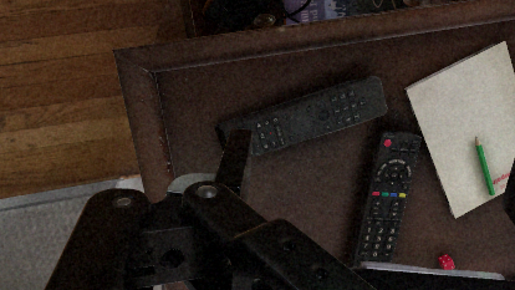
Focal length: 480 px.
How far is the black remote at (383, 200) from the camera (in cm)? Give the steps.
True size ≈ 5.2 cm
Edges: (363, 195), (405, 206)
Apparent size = √((405 − 363)² + (206 − 195)²) = 43 px
Distance from the camera = focal length × true size ÷ apparent size = 480 × 5.2 ÷ 43 = 58.0 cm
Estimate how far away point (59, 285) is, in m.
0.08
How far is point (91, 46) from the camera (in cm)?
110.0
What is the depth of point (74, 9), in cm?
106.7
